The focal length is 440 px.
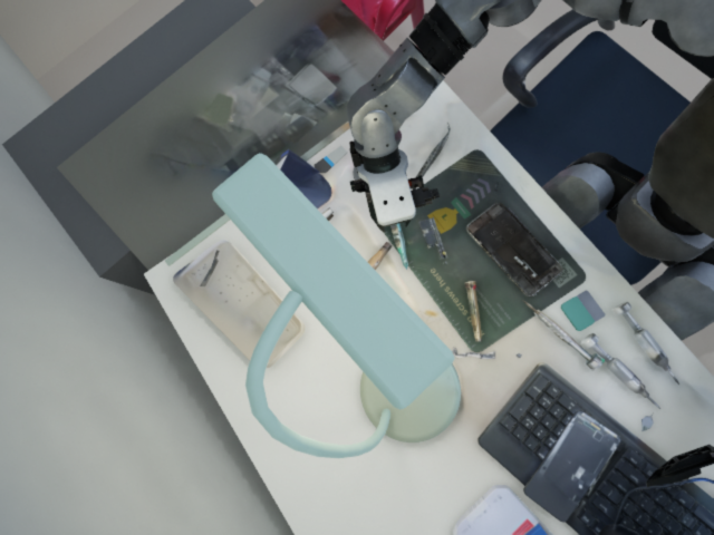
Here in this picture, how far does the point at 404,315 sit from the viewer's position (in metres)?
0.307

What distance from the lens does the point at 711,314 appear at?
65.3cm

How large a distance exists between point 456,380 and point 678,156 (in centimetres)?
37.4

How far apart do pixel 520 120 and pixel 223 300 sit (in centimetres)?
78.3

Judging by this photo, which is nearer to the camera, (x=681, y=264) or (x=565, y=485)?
(x=565, y=485)

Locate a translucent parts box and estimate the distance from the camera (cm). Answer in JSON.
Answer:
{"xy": [244, 311], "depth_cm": 65.5}

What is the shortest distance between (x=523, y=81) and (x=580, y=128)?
21.4cm

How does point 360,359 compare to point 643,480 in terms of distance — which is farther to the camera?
point 643,480

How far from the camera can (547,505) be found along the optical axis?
564mm

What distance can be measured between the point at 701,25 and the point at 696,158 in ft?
0.478

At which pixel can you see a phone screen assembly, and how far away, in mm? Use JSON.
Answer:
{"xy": [577, 453], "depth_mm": 574}

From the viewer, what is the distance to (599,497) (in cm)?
56.4

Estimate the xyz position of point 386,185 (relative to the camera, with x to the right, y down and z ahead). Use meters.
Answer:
(0.036, -0.100, 0.538)

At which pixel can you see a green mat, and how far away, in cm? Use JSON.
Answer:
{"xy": [505, 310], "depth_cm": 64.6}

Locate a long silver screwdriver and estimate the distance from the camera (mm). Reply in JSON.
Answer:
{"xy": [556, 329], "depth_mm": 621}

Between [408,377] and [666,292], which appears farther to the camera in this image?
[666,292]

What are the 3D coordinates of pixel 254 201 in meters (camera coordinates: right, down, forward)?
(-0.078, -0.051, 0.338)

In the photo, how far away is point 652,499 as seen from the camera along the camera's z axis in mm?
565

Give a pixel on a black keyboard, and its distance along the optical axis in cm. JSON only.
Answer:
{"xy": [546, 392], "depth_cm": 60.4}

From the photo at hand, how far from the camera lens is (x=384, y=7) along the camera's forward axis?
1057 mm

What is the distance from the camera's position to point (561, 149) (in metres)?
0.994

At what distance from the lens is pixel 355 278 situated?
31.7cm
